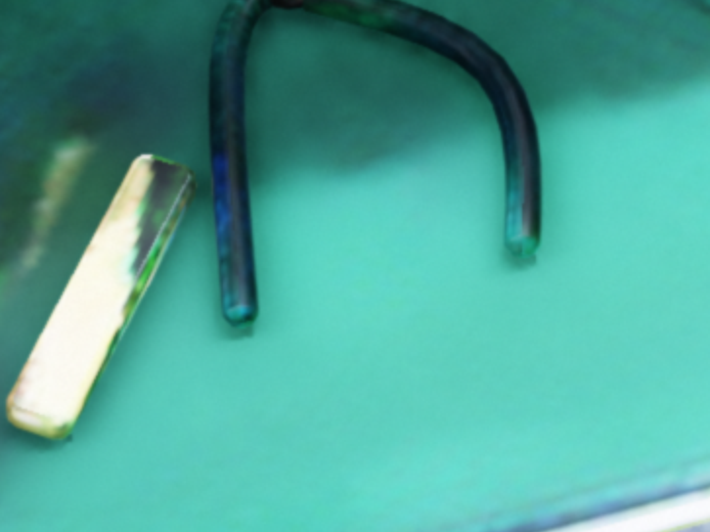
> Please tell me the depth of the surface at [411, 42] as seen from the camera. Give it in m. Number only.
1.33
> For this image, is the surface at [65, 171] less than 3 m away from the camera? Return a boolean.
true
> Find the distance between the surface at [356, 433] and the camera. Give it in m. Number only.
1.27
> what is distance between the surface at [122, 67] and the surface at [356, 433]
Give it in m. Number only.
0.12
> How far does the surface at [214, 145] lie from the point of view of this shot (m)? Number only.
1.31
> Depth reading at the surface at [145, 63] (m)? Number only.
1.33
